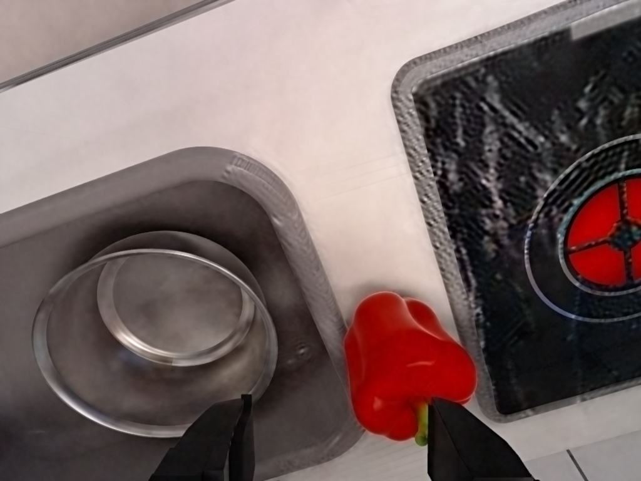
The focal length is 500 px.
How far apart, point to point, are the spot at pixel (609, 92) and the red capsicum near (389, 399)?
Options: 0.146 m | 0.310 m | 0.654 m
0.146 m

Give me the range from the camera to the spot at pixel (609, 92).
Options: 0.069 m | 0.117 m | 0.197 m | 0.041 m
0.197 m

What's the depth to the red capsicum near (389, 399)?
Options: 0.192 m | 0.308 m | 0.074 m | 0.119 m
0.192 m

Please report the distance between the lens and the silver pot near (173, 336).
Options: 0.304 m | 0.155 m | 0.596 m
0.304 m

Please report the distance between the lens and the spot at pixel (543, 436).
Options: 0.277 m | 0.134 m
0.277 m

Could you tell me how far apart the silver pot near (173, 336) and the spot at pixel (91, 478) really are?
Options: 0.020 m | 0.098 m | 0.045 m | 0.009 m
0.098 m

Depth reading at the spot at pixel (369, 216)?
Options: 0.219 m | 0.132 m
0.219 m

